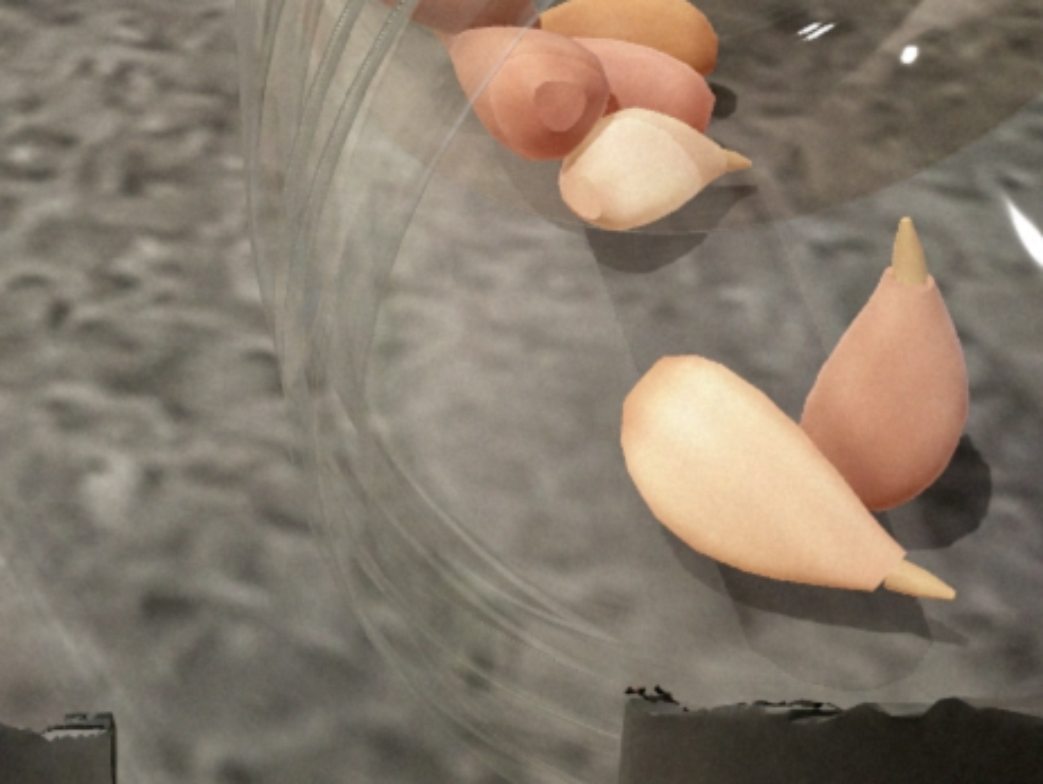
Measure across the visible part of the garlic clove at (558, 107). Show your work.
Physical size: about 1.2 cm
Opposite edges: (492, 107), (604, 107)
Size in the image = 604 - 492 = 112 px
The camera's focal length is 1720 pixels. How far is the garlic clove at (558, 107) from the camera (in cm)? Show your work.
Distance = focal length * physical size / size in the image = 1720 * 1.2 / 112 = 18.4 cm
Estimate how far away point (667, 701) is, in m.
0.09
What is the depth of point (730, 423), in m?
0.15
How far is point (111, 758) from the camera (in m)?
0.09
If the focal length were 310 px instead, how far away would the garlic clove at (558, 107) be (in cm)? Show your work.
Distance = focal length * physical size / size in the image = 310 * 1.2 / 112 = 3.3 cm
